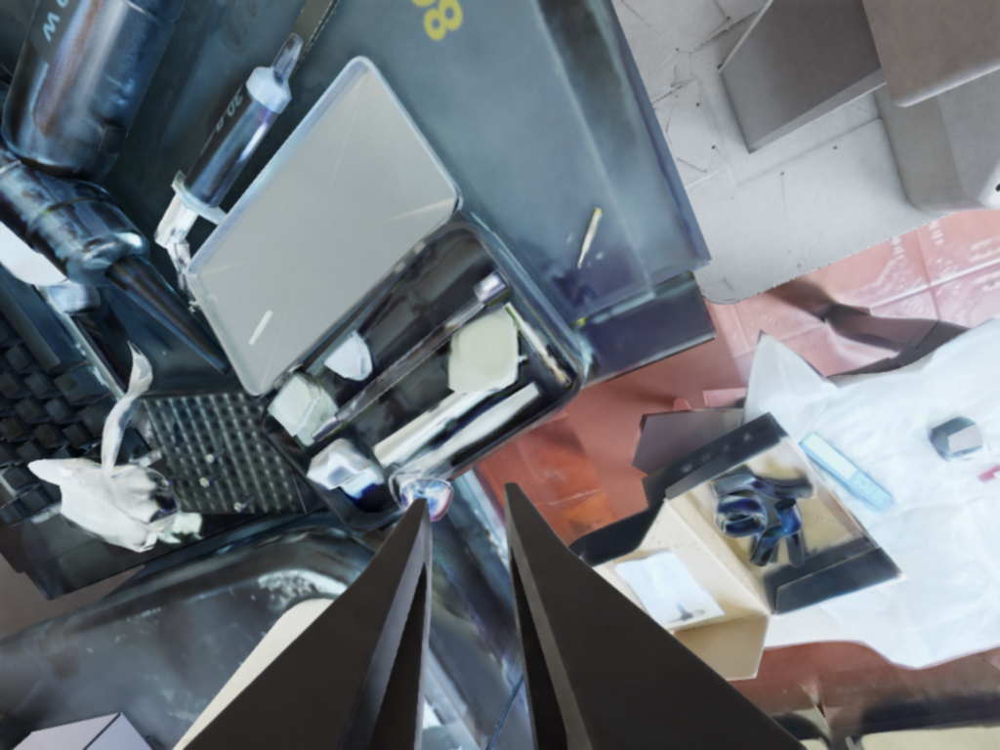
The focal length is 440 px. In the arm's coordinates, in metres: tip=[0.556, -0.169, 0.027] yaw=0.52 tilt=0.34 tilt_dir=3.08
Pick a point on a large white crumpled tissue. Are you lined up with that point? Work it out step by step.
Large white crumpled tissue: pixel (121, 516)
Spot straight below the gripper: (524, 389)
Error right in the picture ≈ -0.263 m
Error up in the picture ≈ -0.096 m
Picture right, in the arm's axes = (cos(yaw), sin(yaw)) = (cos(0.52), sin(0.52)) = (0.868, 0.497)
Picture up, in the arm's axes = (-sin(yaw), cos(yaw)) = (-0.497, 0.868)
Move = error right * picture right + error up * picture up = -0.263 * (0.868, 0.497) + (-0.096) * (-0.497, 0.868) = (-0.181, -0.214) m
New position = tip + move = (0.556, -0.169) + (-0.181, -0.214) = (0.375, -0.383) m
Length of the move = sqrt((-0.181)^2 + (-0.214)^2) = 0.280 m
Lined up (within 0.02 m)? 0.280 >= 0.02, so no
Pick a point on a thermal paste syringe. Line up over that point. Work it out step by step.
Thermal paste syringe: pixel (199, 198)
Spot straight below the gripper: (524, 389)
Error right in the picture ≈ -0.173 m
Error up in the picture ≈ 0.091 m
Picture right, in the arm's axes = (cos(yaw), sin(yaw)) = (cos(0.52), sin(0.52)) = (0.868, 0.497)
Picture up, in the arm's axes = (-sin(yaw), cos(yaw)) = (-0.497, 0.868)
Move = error right * picture right + error up * picture up = -0.173 * (0.868, 0.497) + 0.091 * (-0.497, 0.868) = (-0.195, -0.007) m
New position = tip + move = (0.556, -0.169) + (-0.195, -0.007) = (0.361, -0.176) m
Length of the move = sqrt((-0.195)^2 + (-0.007)^2) = 0.195 m
Lined up to begin with (within 0.02 m)? 0.195 >= 0.02, so no
